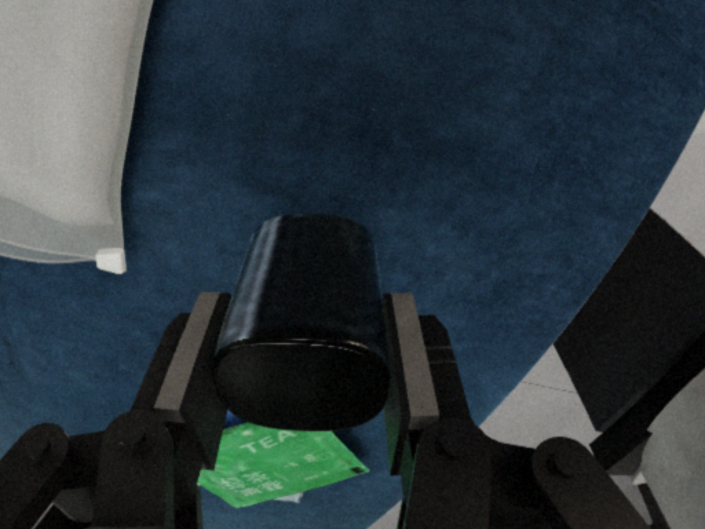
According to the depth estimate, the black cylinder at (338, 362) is 3.1 inches from the camera.
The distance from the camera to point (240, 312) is 3.3 inches.
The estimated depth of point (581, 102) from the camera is 5.2 inches.
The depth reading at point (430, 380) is 3.0 inches.
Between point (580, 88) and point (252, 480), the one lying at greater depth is point (252, 480).
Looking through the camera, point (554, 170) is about 5.8 inches away.
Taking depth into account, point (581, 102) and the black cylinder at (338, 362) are 5.0 inches apart.
